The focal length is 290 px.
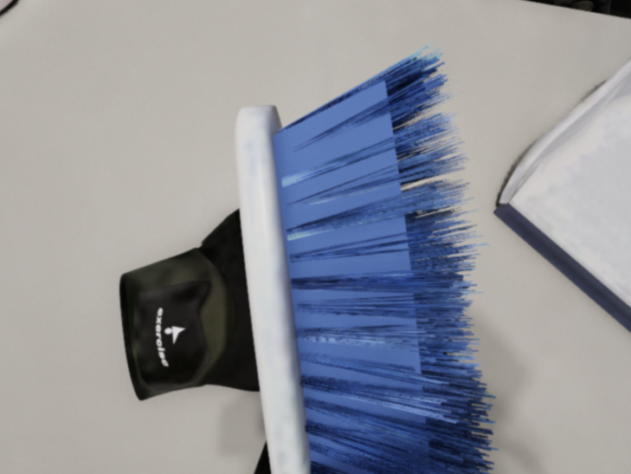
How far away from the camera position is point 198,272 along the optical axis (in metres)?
0.203

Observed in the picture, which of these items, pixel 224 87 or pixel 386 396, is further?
pixel 224 87

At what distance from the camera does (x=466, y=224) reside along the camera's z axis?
21.8 centimetres

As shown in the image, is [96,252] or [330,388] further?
[96,252]

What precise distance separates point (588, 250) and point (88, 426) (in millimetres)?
381

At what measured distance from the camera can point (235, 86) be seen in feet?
0.784

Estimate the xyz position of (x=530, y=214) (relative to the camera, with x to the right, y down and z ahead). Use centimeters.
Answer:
(15.9, -1.7, 20.1)

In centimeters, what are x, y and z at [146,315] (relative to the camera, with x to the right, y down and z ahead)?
(-10.1, 4.7, 19.5)

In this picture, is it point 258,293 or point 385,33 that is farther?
point 385,33

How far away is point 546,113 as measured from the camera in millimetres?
215

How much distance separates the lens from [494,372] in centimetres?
21.3

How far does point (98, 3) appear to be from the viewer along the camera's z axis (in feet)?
0.830

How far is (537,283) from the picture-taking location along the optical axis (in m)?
0.212

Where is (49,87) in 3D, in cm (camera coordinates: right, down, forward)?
(-21.6, -12.5, 25.3)

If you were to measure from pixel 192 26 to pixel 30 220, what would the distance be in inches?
7.93

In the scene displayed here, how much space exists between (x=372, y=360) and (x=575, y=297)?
0.710 ft

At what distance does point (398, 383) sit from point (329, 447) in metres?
0.031

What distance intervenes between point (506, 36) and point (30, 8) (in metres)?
0.406

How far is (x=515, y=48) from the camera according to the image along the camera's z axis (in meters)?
0.219

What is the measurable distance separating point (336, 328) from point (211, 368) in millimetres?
151

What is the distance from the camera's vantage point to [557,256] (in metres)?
0.203
